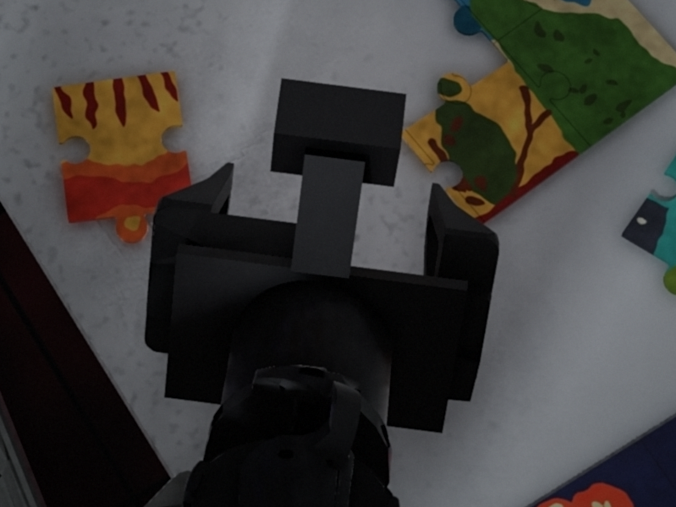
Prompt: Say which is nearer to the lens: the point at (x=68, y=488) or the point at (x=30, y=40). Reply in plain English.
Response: Checking the point at (x=68, y=488) against the point at (x=30, y=40), the one with less depth is the point at (x=30, y=40).

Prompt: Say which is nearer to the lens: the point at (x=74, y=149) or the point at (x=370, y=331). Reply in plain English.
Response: Checking the point at (x=74, y=149) against the point at (x=370, y=331), the one with less depth is the point at (x=370, y=331).

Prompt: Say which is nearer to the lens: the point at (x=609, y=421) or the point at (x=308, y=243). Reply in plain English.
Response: Checking the point at (x=609, y=421) against the point at (x=308, y=243), the one with less depth is the point at (x=308, y=243).

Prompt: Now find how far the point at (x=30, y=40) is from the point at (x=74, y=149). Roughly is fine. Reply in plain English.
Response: The actual distance between the point at (x=74, y=149) and the point at (x=30, y=40) is close to 2 inches.

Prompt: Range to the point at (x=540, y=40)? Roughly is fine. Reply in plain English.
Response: The camera sees the point at (x=540, y=40) at a depth of 39 inches.

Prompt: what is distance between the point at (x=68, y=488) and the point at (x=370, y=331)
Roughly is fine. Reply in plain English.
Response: The distance of the point at (x=68, y=488) from the point at (x=370, y=331) is about 36 inches.

